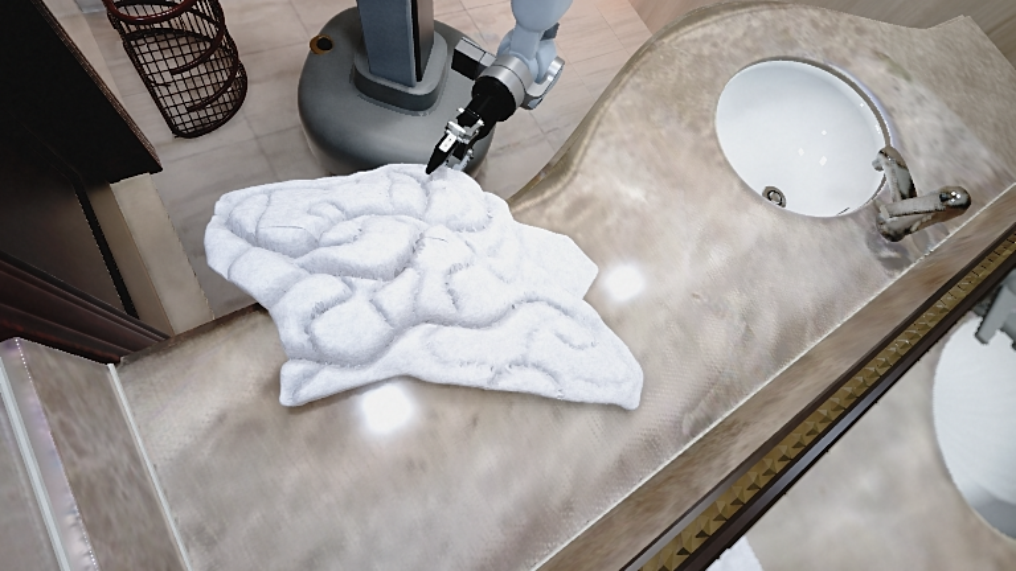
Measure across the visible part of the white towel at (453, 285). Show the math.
True size: about 41.6 cm
Edge pixels: (230, 282), (588, 288)
Size in the image = sqrt((588 - 230)^2 + (288 - 282)^2) = 358 px
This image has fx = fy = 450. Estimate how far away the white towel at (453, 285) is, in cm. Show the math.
Distance = focal length * true size / size in the image = 450 * 41.6 / 358 = 52.3 cm
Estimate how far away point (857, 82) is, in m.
0.959
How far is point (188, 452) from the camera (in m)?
0.447
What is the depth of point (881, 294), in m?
0.739
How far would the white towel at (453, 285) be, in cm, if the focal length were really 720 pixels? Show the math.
Distance = focal length * true size / size in the image = 720 * 41.6 / 358 = 83.7 cm
